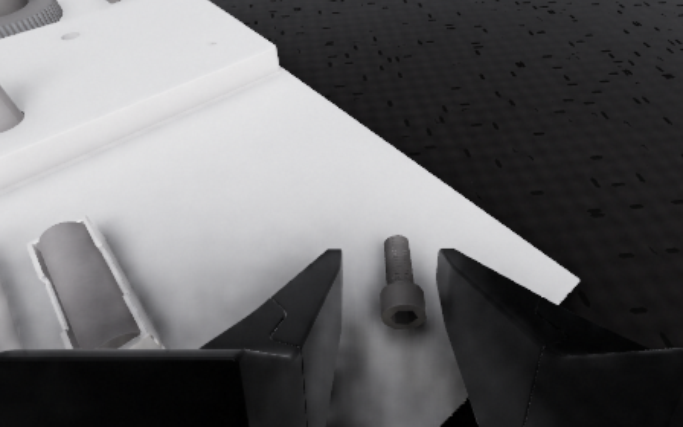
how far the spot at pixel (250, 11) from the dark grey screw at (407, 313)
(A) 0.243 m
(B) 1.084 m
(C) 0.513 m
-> A
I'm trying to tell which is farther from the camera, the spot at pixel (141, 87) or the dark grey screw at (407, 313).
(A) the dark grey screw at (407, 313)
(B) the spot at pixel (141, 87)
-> B
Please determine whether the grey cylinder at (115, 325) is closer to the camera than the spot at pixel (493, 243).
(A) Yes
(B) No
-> A
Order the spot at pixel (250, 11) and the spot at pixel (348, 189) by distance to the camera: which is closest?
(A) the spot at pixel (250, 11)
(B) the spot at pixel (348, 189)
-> B
